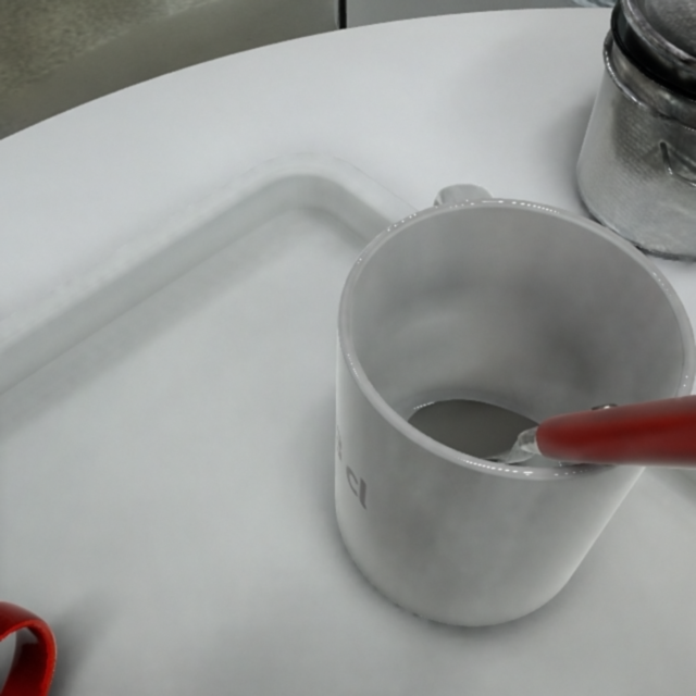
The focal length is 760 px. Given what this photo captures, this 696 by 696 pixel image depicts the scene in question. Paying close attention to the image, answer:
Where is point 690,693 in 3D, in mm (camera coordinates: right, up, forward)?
(98, -99, 220)

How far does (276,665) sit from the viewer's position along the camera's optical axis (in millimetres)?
223

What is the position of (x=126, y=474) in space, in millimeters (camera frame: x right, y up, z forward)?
(-75, -43, 258)

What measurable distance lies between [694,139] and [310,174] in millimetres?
147

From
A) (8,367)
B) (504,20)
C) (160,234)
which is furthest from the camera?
(504,20)

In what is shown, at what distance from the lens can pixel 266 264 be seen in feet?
1.04

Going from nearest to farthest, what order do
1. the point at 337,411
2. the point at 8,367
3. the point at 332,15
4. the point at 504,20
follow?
1. the point at 337,411
2. the point at 8,367
3. the point at 504,20
4. the point at 332,15

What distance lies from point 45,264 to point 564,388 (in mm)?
221

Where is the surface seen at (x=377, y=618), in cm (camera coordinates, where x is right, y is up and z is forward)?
(0.9, -8.2, 23.1)

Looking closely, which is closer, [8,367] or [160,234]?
[8,367]

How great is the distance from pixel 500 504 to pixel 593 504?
0.02 m

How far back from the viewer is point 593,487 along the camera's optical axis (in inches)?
6.27

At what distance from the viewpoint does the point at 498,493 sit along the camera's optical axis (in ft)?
0.52

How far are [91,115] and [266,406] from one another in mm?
203

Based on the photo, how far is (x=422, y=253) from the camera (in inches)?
8.15

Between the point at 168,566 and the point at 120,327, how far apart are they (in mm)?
96

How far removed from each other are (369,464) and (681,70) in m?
0.18

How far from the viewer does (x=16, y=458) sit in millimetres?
262

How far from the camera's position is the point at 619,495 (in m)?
0.17

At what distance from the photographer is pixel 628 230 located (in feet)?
1.05

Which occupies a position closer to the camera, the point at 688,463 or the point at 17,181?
the point at 688,463

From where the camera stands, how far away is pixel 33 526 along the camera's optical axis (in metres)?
0.25

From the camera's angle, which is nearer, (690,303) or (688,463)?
(688,463)
